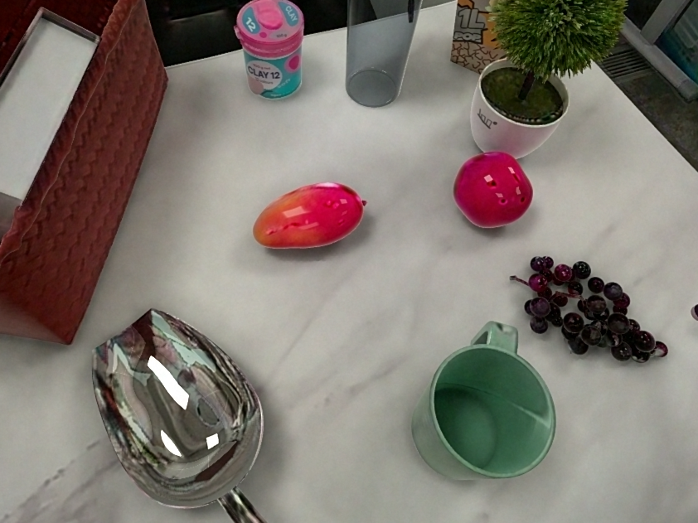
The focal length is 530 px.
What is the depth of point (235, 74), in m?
0.664
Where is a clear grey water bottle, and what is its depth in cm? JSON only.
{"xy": [378, 21], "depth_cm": 53.2}
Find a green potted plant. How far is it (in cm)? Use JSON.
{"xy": [542, 7], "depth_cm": 44.8}
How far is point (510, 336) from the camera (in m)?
0.390
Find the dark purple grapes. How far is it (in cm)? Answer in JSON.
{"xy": [593, 334], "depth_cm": 46.8}
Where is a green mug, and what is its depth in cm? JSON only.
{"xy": [483, 427], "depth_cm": 45.6}
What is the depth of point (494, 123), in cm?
54.9
